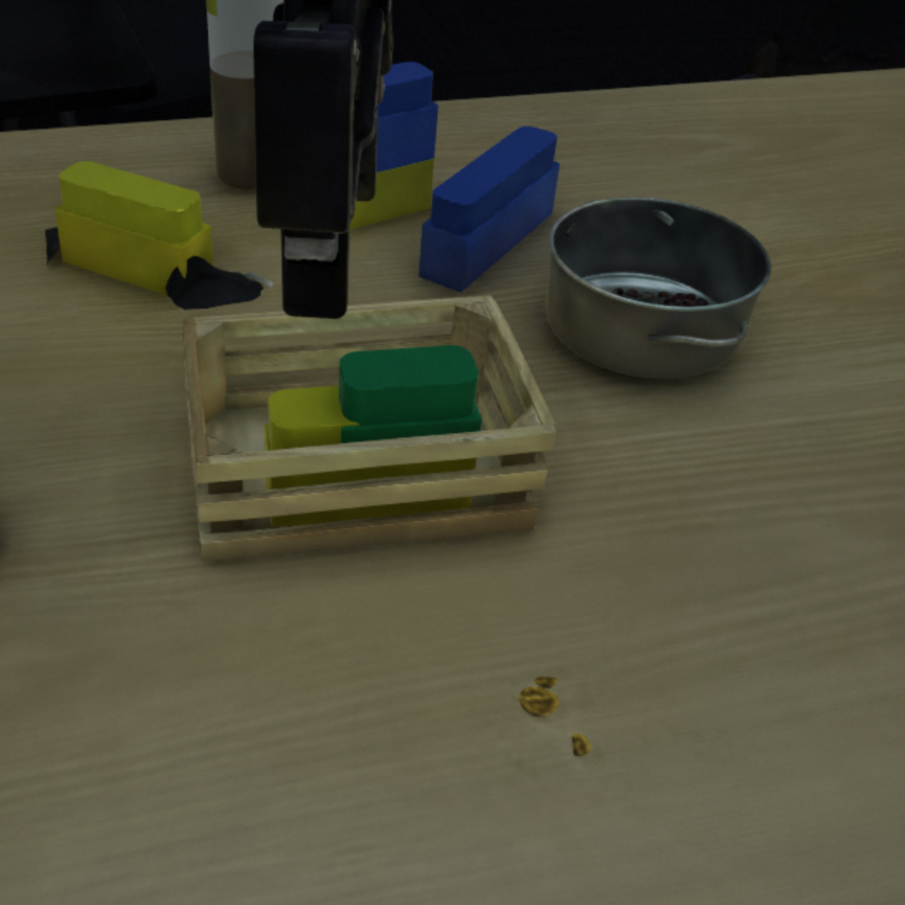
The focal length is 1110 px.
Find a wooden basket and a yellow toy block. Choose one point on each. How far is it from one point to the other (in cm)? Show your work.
Wooden basket: at (235, 455), depth: about 47.0 cm
Yellow toy block: at (109, 225), depth: about 66.5 cm
Offset across the image: about 15.8 cm
Depth offset = 66.5 - 47.0 = 19.5 cm
Total distance = sqrt(offset across the image^2 + depth offset^2) = sqrt(15.8^2 + 19.5^2) = 25.1 cm
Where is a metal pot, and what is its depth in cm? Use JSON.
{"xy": [723, 261], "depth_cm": 65.7}
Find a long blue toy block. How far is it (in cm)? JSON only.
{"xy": [499, 187], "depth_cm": 67.5}
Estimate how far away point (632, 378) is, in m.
0.617
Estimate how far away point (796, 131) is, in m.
0.877
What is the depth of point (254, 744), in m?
0.428
